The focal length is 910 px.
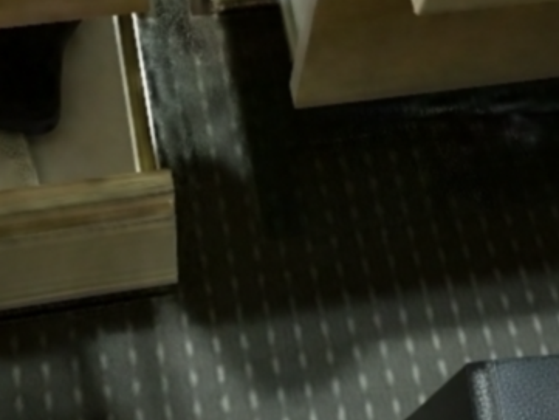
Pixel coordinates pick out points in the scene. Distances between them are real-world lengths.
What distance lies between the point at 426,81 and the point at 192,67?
0.39m

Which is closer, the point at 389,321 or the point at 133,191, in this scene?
the point at 133,191

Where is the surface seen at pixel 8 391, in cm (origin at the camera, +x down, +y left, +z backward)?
(15.9, 23.8, -80.2)

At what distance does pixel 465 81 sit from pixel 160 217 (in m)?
0.24

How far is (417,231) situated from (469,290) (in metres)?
0.08

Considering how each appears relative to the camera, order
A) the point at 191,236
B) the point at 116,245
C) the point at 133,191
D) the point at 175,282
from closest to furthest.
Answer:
the point at 133,191
the point at 116,245
the point at 175,282
the point at 191,236

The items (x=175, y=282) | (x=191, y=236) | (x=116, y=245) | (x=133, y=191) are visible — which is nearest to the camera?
(x=133, y=191)

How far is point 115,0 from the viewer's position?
1.999 feet

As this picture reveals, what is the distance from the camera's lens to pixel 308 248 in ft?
2.88

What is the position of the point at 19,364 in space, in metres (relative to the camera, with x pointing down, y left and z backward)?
(0.138, 0.231, -0.811)

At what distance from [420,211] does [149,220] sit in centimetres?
32.8

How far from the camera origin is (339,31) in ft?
1.73

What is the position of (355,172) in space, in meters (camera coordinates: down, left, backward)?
(-0.037, -0.076, -0.911)

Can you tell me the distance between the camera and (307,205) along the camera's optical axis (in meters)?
0.89

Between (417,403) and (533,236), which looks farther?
(533,236)

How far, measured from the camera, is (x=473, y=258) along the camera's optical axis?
887 mm

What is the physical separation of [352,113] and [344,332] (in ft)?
0.76

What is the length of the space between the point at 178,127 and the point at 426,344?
1.058 feet

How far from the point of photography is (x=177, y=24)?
3.146 ft

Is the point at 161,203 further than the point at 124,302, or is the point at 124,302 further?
the point at 124,302

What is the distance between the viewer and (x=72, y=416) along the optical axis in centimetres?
79.8

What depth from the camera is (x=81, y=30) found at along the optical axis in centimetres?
89.3

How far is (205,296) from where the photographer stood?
85.0cm
